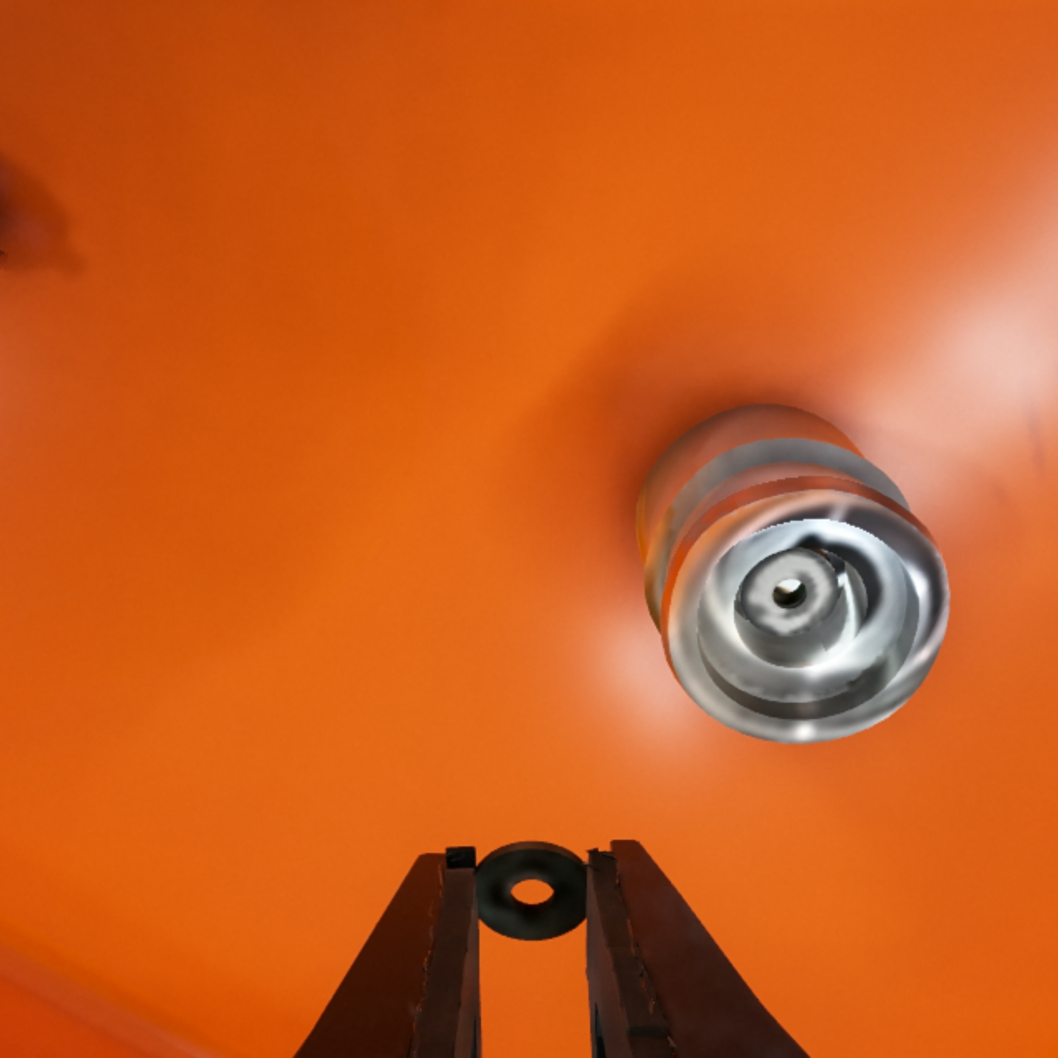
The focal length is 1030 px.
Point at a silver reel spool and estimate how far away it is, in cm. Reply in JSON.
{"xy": [794, 467], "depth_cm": 11.6}
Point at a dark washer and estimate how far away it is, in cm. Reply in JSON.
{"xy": [551, 865], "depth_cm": 9.2}
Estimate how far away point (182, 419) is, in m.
0.14
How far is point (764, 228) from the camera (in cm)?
12.3
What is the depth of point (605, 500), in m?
0.14
